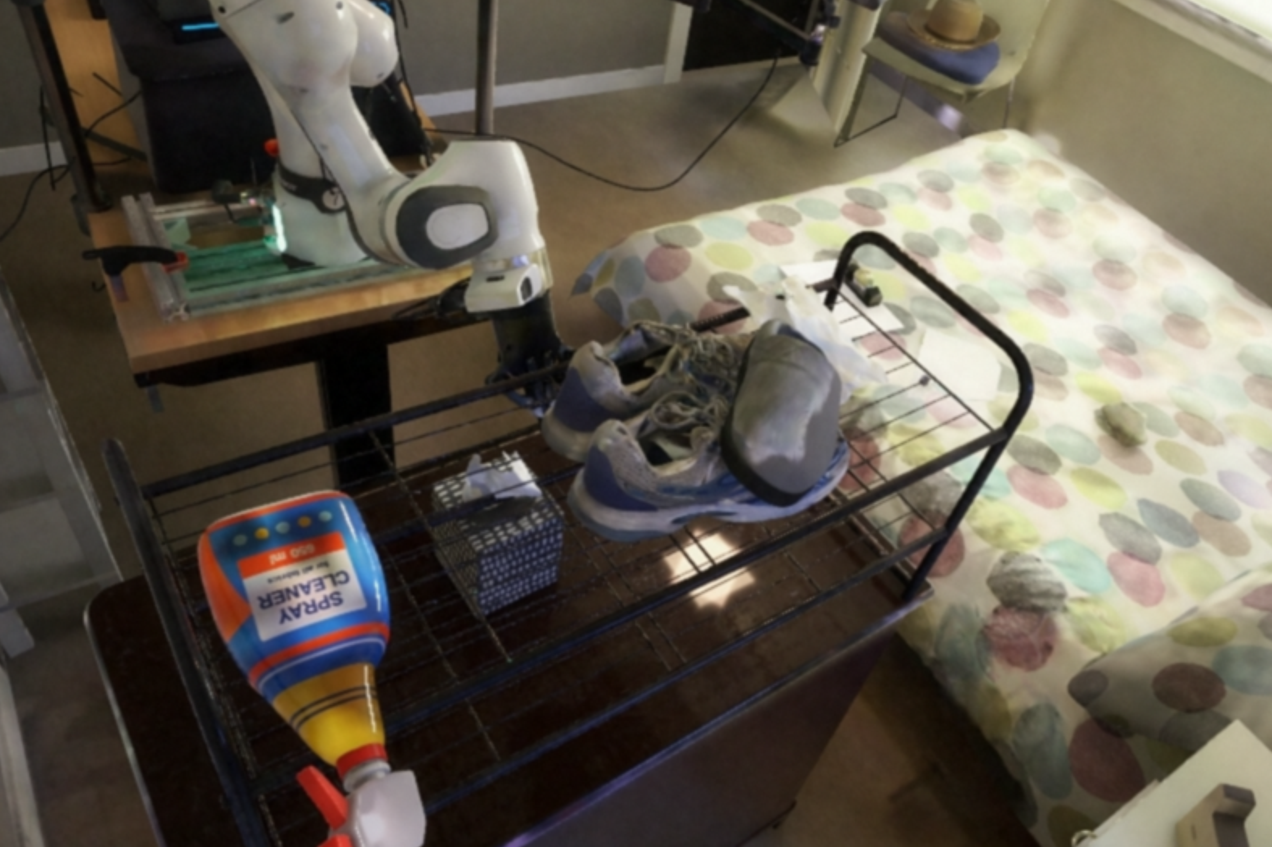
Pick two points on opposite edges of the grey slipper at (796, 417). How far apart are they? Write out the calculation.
Physical size ~ 9.3 cm
Endpoints: (733, 400), (836, 429)
Size in the image = sqrt((836 - 733)**2 + (429 - 400)**2) = 107 px
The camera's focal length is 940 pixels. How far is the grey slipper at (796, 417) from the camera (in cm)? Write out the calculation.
Depth = focal length * physical size / size in the image = 940 * 9.3 / 107 = 81.7 cm
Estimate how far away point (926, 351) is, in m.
2.22
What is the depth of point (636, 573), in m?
1.19
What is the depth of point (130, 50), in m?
1.39
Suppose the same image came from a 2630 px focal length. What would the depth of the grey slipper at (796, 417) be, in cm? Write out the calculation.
Depth = focal length * physical size / size in the image = 2630 * 9.3 / 107 = 228.6 cm
